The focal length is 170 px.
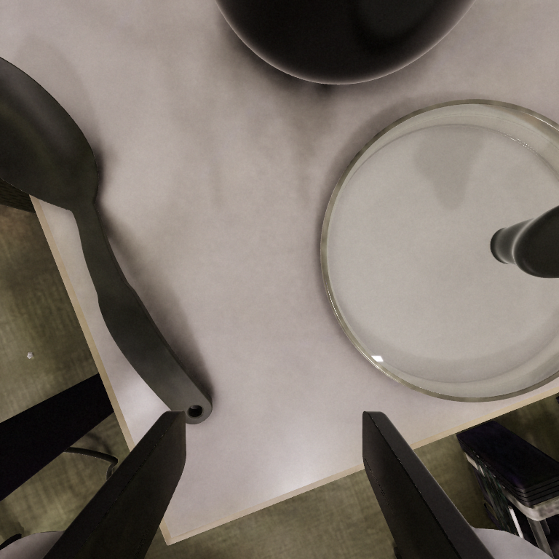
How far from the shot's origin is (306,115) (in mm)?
149

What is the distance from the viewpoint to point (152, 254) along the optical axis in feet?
0.489

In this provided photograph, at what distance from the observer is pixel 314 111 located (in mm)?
149

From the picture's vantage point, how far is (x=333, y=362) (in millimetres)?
149

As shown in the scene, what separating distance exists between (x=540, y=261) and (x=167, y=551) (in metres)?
1.189

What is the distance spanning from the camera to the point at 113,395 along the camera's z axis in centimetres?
14.9

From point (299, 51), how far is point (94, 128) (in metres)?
0.179

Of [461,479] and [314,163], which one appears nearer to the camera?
[314,163]

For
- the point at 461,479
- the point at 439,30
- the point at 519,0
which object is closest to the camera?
the point at 439,30

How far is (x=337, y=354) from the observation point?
0.149 meters

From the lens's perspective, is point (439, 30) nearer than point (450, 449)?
Yes

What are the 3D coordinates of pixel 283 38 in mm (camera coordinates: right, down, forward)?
(3, -162, 115)

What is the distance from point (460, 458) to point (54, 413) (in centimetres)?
110.0

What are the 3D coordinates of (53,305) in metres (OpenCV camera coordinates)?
(-0.778, 0.089, 0.592)

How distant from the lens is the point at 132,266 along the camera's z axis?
0.149 m

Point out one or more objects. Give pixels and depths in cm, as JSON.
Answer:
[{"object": "black spoon", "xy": [67, 165], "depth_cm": 14.5}]

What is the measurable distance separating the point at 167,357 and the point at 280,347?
86 mm

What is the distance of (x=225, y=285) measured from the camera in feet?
0.489
